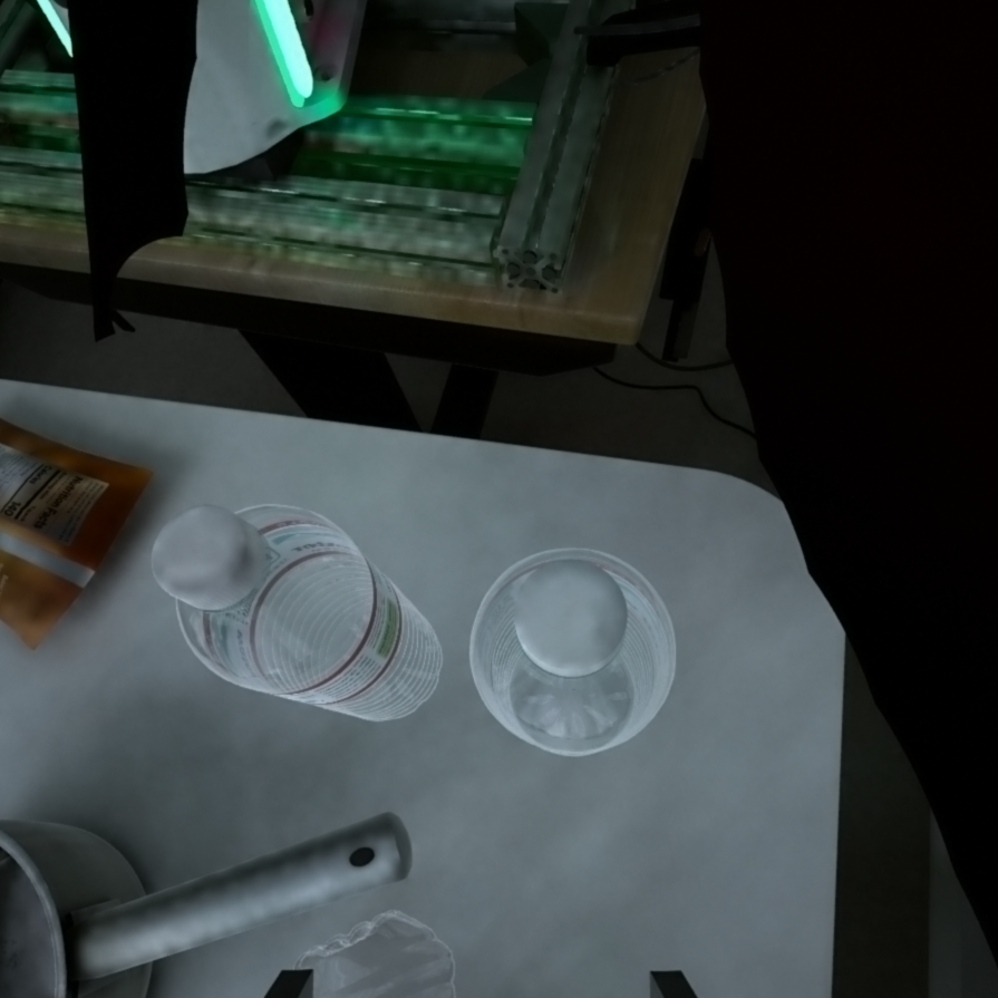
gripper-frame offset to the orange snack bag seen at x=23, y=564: 26 centimetres to the left, 13 centimetres up, 20 centimetres forward
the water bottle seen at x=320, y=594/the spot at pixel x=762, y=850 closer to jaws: the water bottle seen at x=320, y=594
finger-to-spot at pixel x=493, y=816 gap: 17 centimetres
